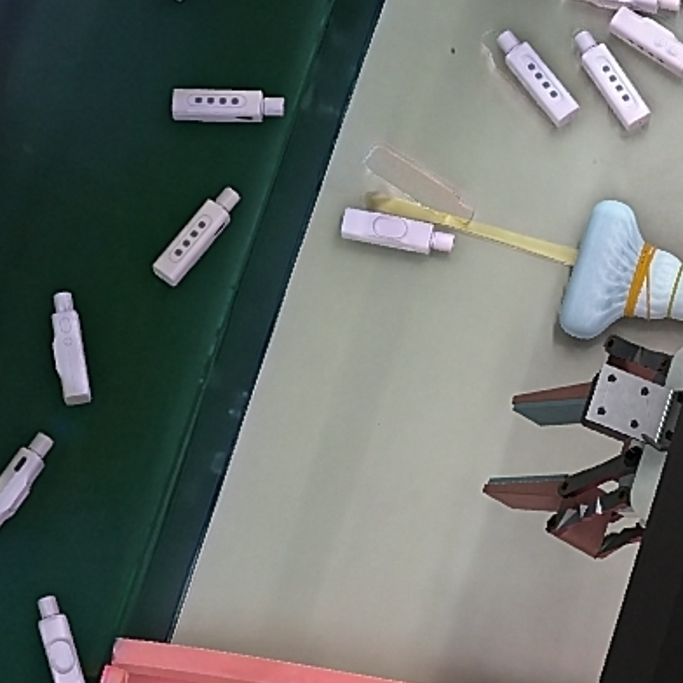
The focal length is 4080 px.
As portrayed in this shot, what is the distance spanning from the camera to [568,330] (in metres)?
2.023

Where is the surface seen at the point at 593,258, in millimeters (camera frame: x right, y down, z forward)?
(125, -41, 2026)

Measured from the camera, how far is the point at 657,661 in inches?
46.14

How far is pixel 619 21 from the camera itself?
6.806ft

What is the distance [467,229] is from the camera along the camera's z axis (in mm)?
2057

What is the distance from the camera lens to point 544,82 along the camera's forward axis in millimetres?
2067

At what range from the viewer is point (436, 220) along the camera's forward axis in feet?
6.756

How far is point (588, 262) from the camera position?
6.646 ft

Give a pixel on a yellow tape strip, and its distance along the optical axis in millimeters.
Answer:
(534, 244), 2052 millimeters

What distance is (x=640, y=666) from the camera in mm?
1172

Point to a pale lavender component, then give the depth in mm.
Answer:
(389, 232), 2045 mm
